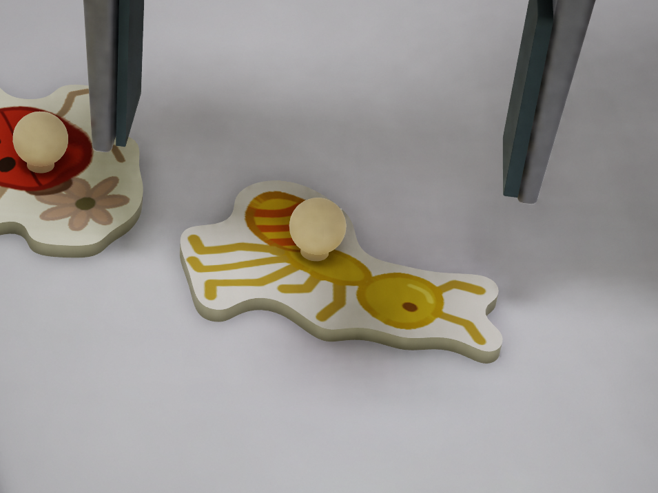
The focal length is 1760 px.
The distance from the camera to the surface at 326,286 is 37.6 centimeters.
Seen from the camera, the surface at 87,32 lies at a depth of 34.1 centimeters.
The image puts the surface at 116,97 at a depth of 35.5 centimeters.
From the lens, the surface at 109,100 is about 35.1 centimeters away.
